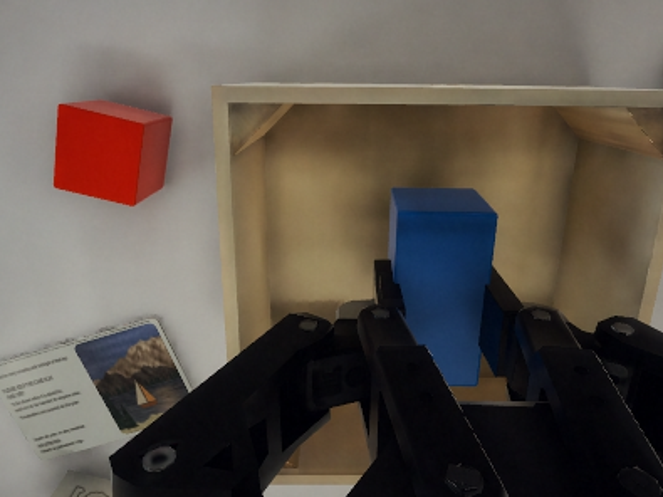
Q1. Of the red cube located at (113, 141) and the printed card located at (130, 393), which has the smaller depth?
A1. The red cube is in front.

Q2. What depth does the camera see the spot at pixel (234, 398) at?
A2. Estimated at 0.093 metres.

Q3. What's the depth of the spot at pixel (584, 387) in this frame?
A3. Looks like 0.089 metres.

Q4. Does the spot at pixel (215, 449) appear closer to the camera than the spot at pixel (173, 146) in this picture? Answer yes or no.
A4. yes

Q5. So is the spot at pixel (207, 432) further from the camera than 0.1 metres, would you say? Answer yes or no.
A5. no

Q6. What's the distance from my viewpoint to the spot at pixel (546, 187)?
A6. Roughly 0.191 metres.

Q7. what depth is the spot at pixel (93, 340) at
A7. Approximately 0.222 metres.

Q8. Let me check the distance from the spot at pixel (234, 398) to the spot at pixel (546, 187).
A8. Roughly 0.152 metres.

